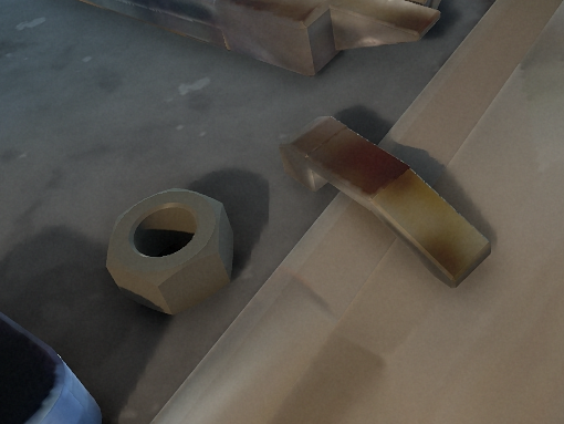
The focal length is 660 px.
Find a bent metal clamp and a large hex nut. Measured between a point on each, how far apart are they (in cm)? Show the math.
Bent metal clamp: at (442, 245), depth ~ 12.8 cm
Large hex nut: at (213, 248), depth ~ 12.6 cm
Offset in the image plane ~ 4.4 cm
Depth offset = 12.8 - 12.6 = 0.2 cm
Straight-line distance = sqrt(offset in the image plane**2 + depth offset**2) = sqrt(4.4**2 + 0.2**2) = 4.4 cm
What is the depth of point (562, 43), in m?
0.181
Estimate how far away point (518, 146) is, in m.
0.154
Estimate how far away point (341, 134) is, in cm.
14.5
